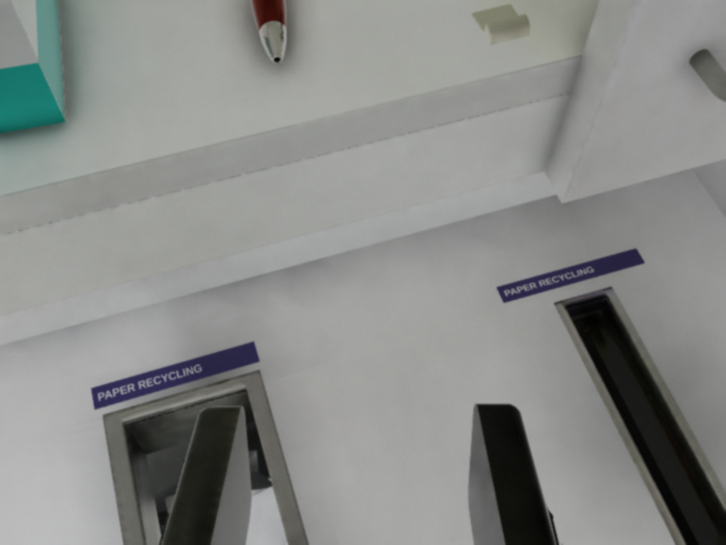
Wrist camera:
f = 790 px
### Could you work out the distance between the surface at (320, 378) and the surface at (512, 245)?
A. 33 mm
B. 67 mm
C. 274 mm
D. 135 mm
C

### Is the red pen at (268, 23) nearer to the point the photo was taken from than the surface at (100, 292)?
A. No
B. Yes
B

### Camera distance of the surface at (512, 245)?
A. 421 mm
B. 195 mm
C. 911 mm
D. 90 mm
C

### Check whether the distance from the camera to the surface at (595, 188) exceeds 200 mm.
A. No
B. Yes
B

